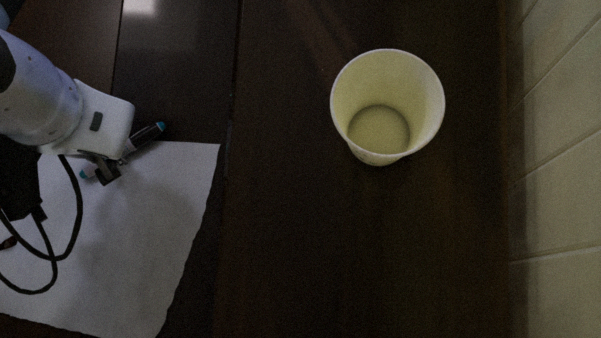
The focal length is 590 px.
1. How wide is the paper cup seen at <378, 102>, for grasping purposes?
~0.091 metres.
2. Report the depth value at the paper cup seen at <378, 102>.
~0.570 metres.
